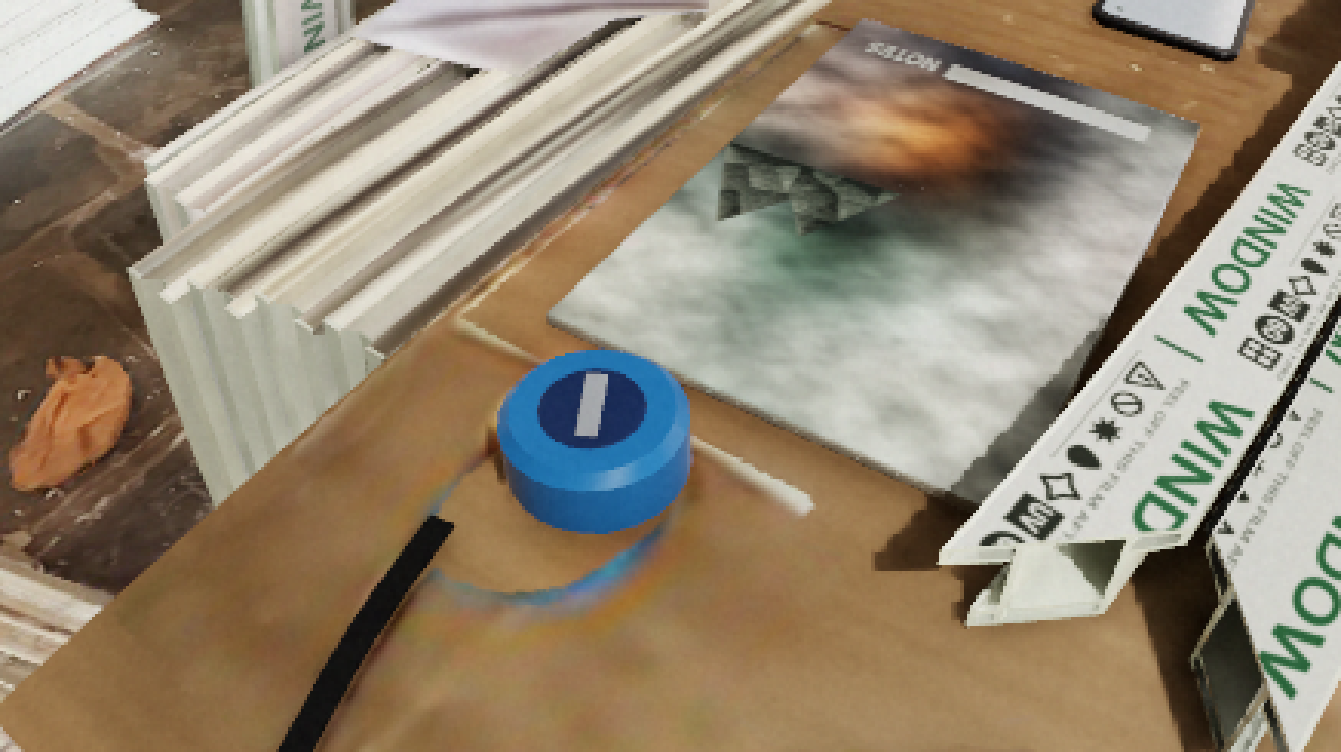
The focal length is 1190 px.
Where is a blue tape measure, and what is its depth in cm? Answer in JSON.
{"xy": [612, 443], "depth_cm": 35.0}
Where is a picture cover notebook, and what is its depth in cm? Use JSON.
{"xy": [857, 286], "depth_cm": 42.5}
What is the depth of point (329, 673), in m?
0.328
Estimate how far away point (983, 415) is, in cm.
37.6
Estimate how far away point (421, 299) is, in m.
0.462
